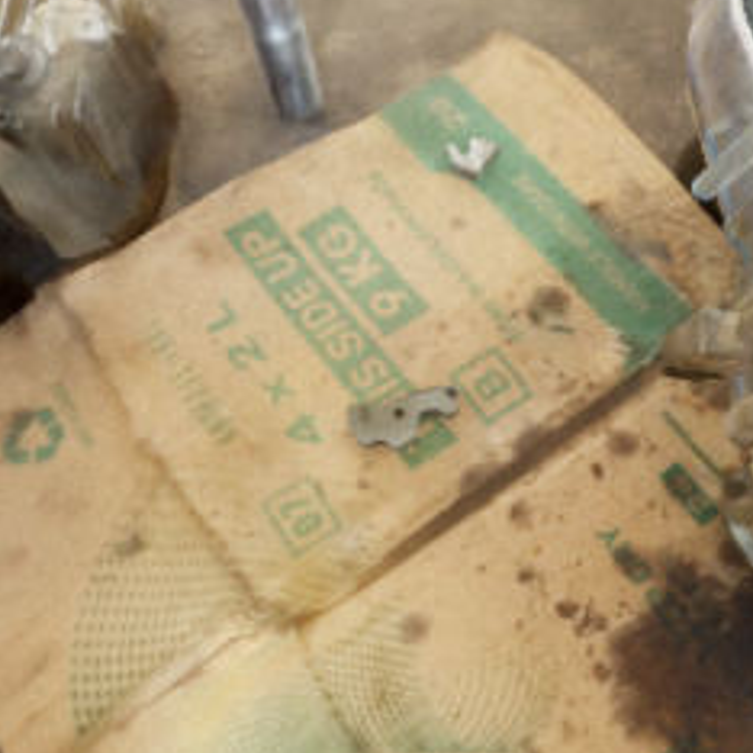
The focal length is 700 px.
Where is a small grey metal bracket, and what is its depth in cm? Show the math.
Pixel: (429, 403)
Endpoints: (353, 434), (459, 408)
Span in the image = √((459 - 353)² + (434 - 408)²) = 109 px
Real span ≈ 6.0 cm
Distance from the camera = focal length · real span / span in the image = 700 · 6.0 / 109 = 38.5 cm
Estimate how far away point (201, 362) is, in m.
0.405
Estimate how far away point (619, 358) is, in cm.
41.8
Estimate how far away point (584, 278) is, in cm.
43.5
